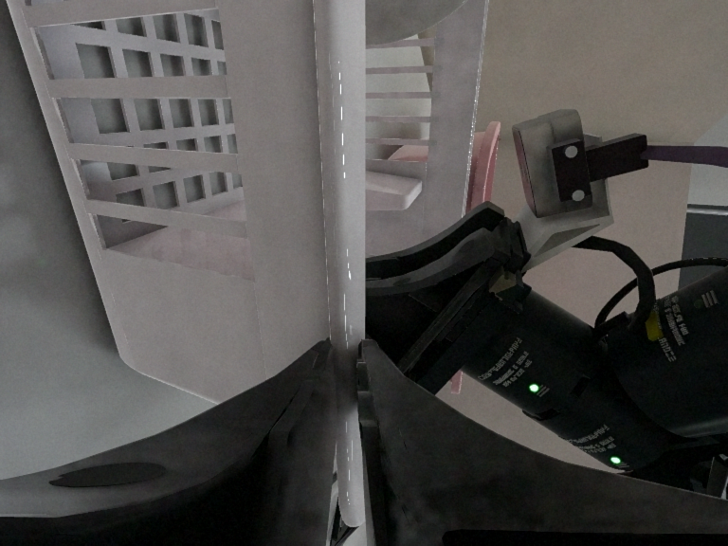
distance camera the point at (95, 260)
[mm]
152 mm.
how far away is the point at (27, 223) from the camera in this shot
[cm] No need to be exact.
14 cm.
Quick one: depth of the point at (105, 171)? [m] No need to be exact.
0.16 m.
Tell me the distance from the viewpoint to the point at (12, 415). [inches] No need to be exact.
6 in.
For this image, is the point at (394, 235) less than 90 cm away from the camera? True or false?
True.
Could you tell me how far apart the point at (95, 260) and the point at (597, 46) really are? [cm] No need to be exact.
75 cm.
